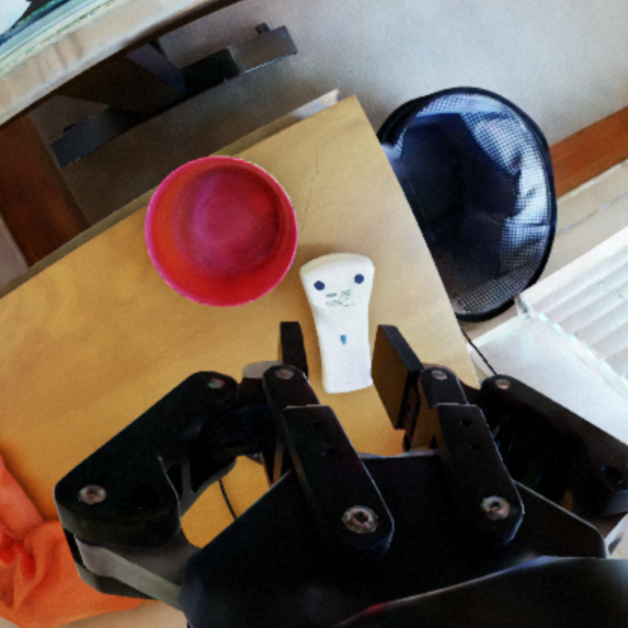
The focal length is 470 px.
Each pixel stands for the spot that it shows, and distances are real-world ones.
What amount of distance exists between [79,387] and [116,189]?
796mm

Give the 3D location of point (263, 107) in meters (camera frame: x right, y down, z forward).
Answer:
(-0.114, -0.498, 1.051)

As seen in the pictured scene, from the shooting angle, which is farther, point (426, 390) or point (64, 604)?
point (64, 604)

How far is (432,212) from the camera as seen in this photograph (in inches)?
28.54

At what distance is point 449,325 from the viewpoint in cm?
45.2

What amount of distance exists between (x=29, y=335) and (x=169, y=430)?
416 millimetres

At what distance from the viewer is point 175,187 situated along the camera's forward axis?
14.09 inches

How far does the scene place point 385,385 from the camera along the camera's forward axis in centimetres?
15.8

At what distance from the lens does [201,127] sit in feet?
3.46

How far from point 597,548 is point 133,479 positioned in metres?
0.09

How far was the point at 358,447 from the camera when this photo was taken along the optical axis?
49.5cm

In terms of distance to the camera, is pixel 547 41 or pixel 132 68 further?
pixel 547 41

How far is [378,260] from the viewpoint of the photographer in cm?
42.2

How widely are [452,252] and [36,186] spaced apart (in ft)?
3.42

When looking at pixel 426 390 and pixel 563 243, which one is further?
pixel 563 243

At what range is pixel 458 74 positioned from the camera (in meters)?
1.06

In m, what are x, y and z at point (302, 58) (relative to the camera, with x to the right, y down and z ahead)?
(-0.014, -0.617, 1.015)
